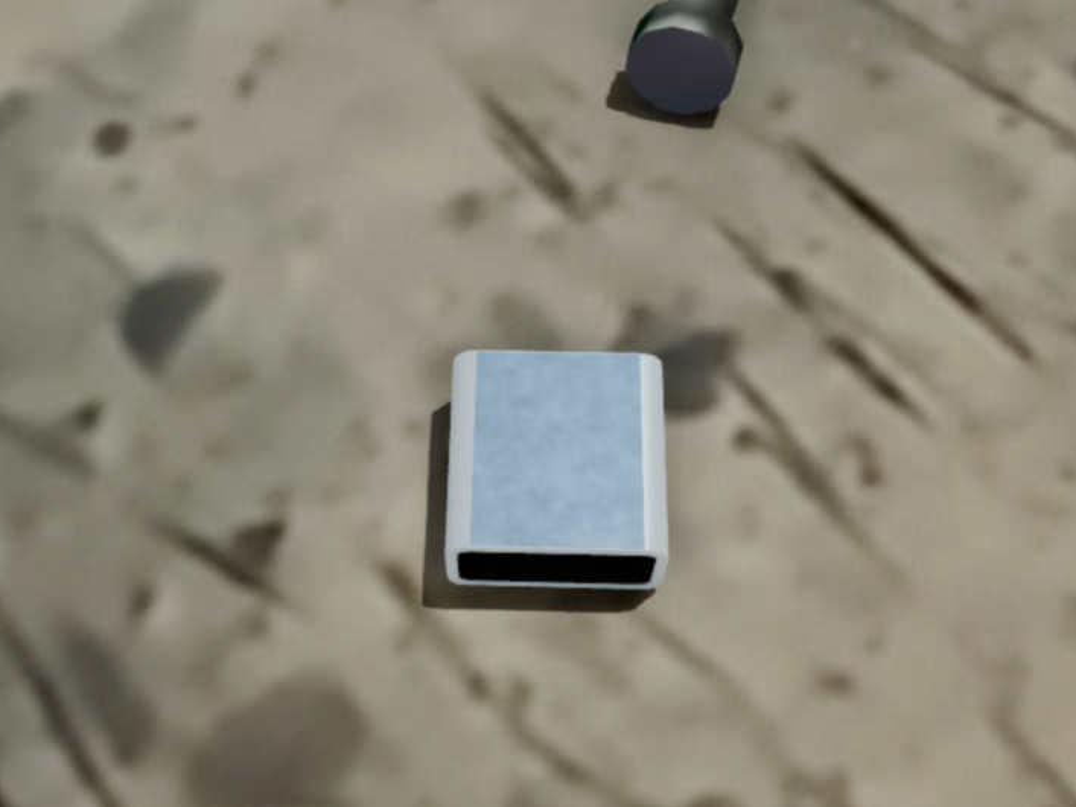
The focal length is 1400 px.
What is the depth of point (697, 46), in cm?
22.0
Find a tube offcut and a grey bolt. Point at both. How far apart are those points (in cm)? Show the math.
Tube offcut: at (556, 494), depth: about 18.6 cm
Grey bolt: at (702, 31), depth: about 21.8 cm
Difference in the image plane: about 7.4 cm
Depth difference = 21.8 - 18.6 = 3.2 cm
Straight-line distance = sqrt(difference in the image plane^2 + depth difference^2) = sqrt(7.4^2 + 3.2^2) = 8.1 cm
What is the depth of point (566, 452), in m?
0.189
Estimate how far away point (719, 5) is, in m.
0.228
